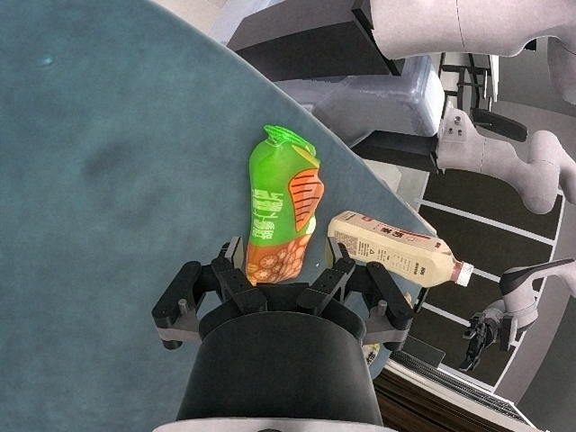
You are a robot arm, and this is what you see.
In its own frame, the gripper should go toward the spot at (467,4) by 24.8 centimetres right and 28.9 centimetres up.
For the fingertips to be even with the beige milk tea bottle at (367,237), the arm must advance 13.8 centimetres.
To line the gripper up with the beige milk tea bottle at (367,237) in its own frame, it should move 11.5 centimetres right and 5.7 centimetres down.
